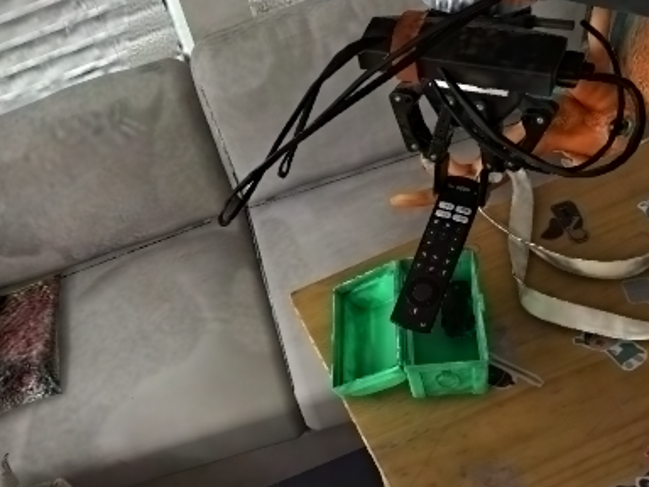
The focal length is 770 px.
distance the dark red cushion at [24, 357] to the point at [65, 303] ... 0.2 meters
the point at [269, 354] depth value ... 1.5 meters
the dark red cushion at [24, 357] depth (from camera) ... 1.6 meters
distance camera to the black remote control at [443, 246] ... 0.7 meters
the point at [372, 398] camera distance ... 0.8 meters
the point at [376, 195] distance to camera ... 1.8 meters
